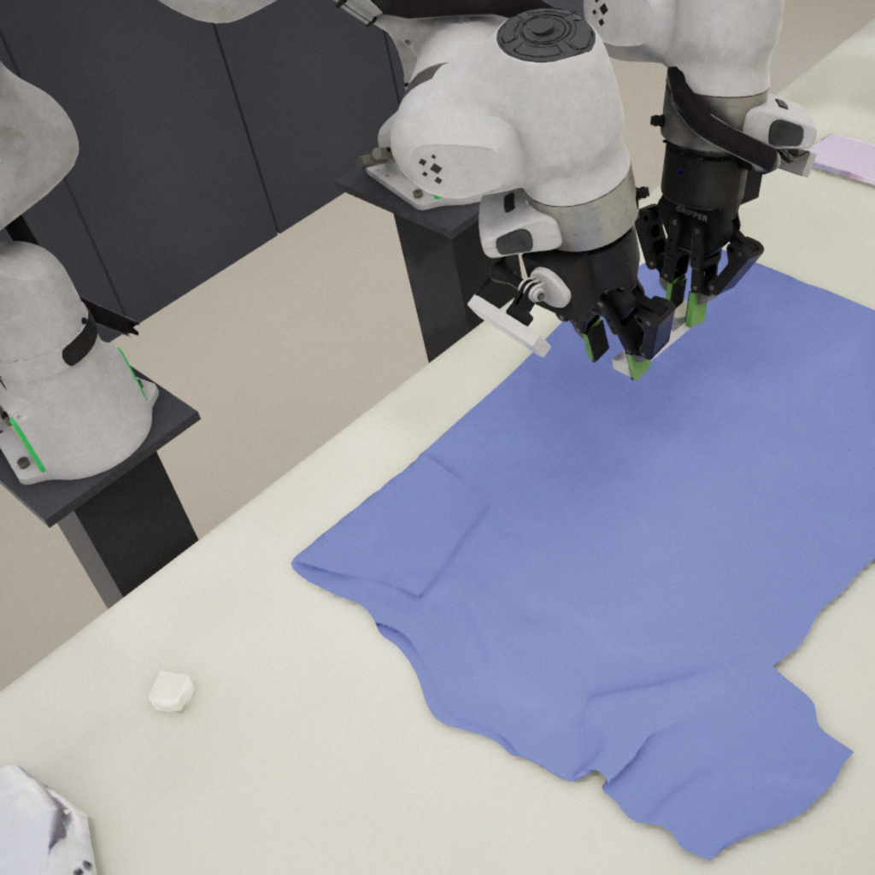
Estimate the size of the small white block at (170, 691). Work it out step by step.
True size: about 3.6 cm
Endpoints: (151, 689), (191, 695)
Apparent size = sqrt((191 - 151)^2 + (695 - 689)^2) = 40 px
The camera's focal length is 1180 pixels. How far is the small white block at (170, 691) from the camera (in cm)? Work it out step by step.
Distance from the camera = focal length * true size / apparent size = 1180 * 3.6 / 40 = 106.2 cm
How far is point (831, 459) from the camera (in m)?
1.133
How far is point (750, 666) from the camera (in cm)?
98.2
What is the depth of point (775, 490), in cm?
112.1
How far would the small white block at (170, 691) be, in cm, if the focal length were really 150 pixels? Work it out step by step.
Distance from the camera = focal length * true size / apparent size = 150 * 3.6 / 40 = 13.5 cm
